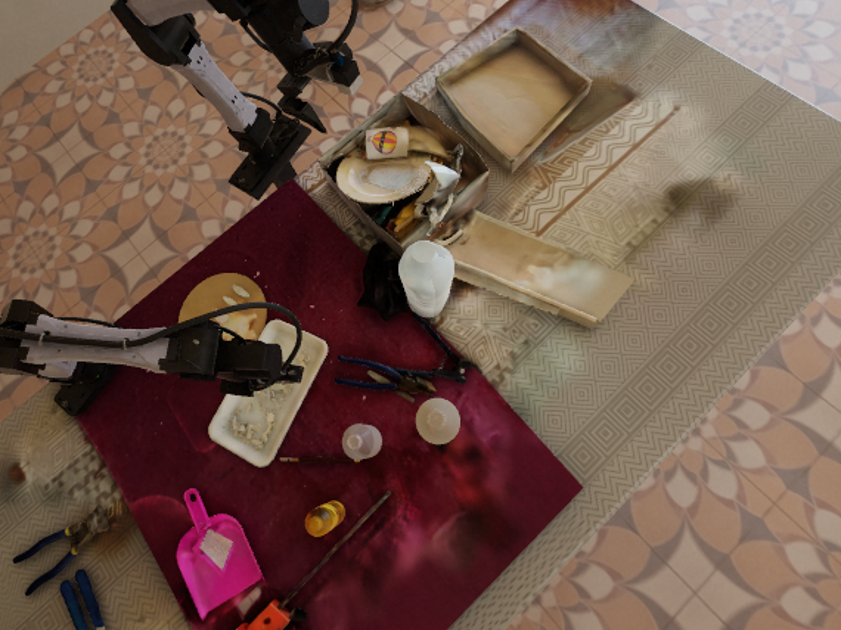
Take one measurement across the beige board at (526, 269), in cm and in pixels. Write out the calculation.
Actual size ≈ 34.8 cm
Edges: (444, 234), (612, 307)
Size in the image = √((612 - 444)² + (307 - 234)²) = 183 px
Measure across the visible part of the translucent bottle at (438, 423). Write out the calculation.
Actual size ≈ 7.1 cm
Edges: (438, 398), (438, 444)
Size in the image = 444 - 398 = 46 px
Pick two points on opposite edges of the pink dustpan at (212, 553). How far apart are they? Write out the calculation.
Actual size ≈ 20.5 cm
Edges: (185, 492), (232, 597)
Size in the image = √((232 - 185)² + (597 - 492)²) = 115 px
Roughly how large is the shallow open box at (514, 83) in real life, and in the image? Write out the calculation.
Actual size ≈ 28.3 cm
Edges: (467, 131), (550, 48)
Size in the image = √((550 - 467)² + (131 - 48)²) = 117 px
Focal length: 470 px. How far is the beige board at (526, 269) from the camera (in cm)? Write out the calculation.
Distance from the camera = focal length · actual size / size in the image = 470 · 34.8 / 183 = 89.4 cm
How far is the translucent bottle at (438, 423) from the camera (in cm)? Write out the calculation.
Distance from the camera = focal length · actual size / size in the image = 470 · 7.1 / 46 = 72.5 cm
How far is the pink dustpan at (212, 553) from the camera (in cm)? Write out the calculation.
Distance from the camera = focal length · actual size / size in the image = 470 · 20.5 / 115 = 83.8 cm
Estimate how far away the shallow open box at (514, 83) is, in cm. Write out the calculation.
Distance from the camera = focal length · actual size / size in the image = 470 · 28.3 / 117 = 113.7 cm
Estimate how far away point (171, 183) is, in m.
2.175
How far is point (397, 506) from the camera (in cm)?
87.3
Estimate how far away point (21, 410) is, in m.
1.040
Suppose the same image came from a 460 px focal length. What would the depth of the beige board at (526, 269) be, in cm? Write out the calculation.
Distance from the camera = focal length · actual size / size in the image = 460 · 34.8 / 183 = 87.5 cm
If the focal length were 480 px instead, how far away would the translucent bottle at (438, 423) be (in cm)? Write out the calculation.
Distance from the camera = focal length · actual size / size in the image = 480 · 7.1 / 46 = 74.1 cm
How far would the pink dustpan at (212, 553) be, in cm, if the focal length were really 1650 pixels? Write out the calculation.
Distance from the camera = focal length · actual size / size in the image = 1650 · 20.5 / 115 = 294.1 cm
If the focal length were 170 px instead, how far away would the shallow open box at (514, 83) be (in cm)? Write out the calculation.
Distance from the camera = focal length · actual size / size in the image = 170 · 28.3 / 117 = 41.1 cm
